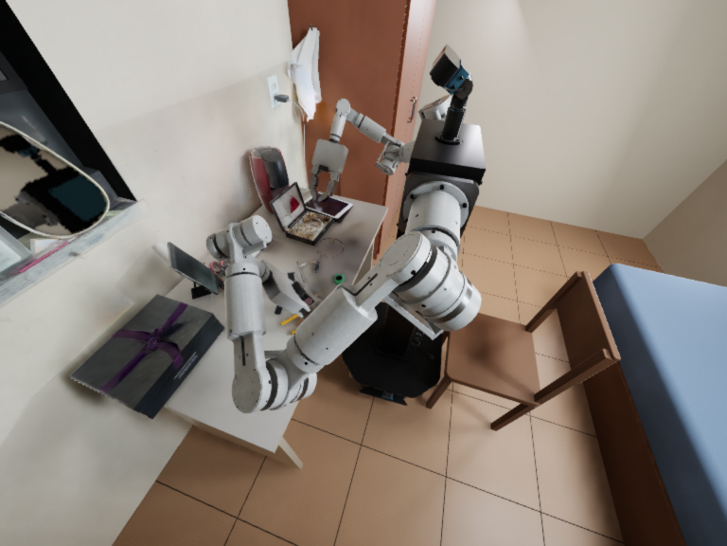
Ranking the dark grey tablet at (203, 273) and the black gift box at (196, 351) by distance from the camera, which comes out farther? Answer in a sentence. From the camera's viewpoint, the farther of the dark grey tablet at (203, 273) and the black gift box at (196, 351) is the dark grey tablet.
In this picture, how far from the camera is the black jewelry box at (279, 198) in inches? Answer in a sentence. The black jewelry box at (279, 198) appears at a camera distance of 48.0 inches.
Taking 100 inches as the threshold, is point (316, 502) beyond it from the camera? No.
